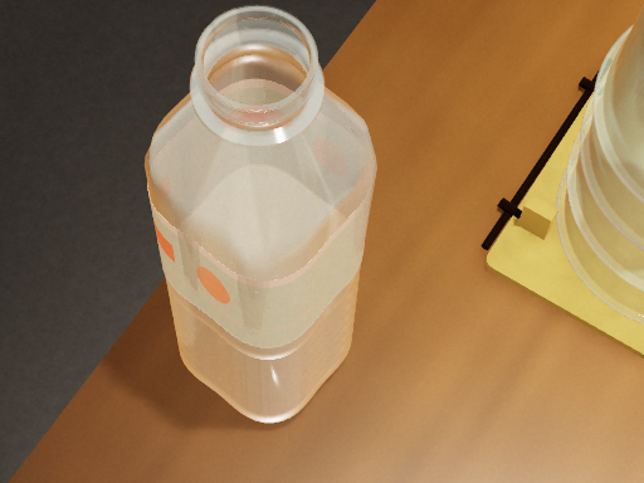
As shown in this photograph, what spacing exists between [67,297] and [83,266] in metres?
0.021

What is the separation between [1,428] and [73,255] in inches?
4.23

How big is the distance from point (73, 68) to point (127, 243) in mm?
122

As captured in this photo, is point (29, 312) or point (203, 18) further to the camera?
point (203, 18)

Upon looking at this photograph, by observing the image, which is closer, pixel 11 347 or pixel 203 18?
pixel 11 347

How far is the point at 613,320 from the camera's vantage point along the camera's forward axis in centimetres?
57.7

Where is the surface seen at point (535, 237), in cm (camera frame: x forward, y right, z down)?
(59.1, 8.4, -0.2)

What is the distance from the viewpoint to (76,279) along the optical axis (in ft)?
2.802

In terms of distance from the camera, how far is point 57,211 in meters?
0.871

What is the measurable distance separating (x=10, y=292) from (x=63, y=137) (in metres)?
0.102

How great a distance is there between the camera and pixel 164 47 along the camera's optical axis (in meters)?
0.917

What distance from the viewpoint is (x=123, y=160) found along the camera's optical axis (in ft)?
2.904

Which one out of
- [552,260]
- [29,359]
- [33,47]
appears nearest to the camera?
[552,260]

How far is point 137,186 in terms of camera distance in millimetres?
878

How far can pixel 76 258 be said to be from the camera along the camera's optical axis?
859 millimetres

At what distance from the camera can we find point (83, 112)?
0.897 meters

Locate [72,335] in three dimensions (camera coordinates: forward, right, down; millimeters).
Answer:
(840, -140, 52)
